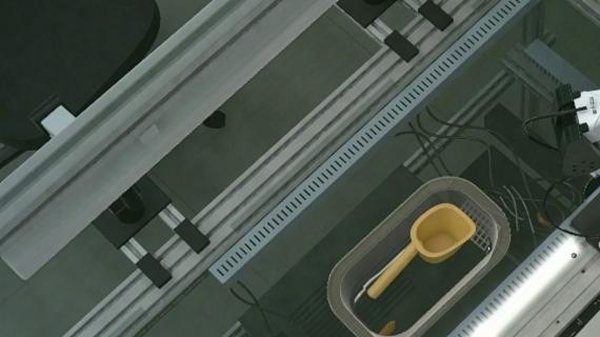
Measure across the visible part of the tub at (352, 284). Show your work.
Physical size ≈ 32.5 cm
Edges: (348, 328), (487, 197)
Size in pixels = √((487 - 348)² + (328 - 197)²) = 191 px
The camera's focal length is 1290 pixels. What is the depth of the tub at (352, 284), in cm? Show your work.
Depth = focal length × physical size / size in pixels = 1290 × 32.5 / 191 = 219.5 cm
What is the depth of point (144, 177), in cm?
233.1
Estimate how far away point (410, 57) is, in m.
2.377
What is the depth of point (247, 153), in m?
3.189
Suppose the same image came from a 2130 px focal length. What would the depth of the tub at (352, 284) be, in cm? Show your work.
Depth = focal length × physical size / size in pixels = 2130 × 32.5 / 191 = 362.4 cm
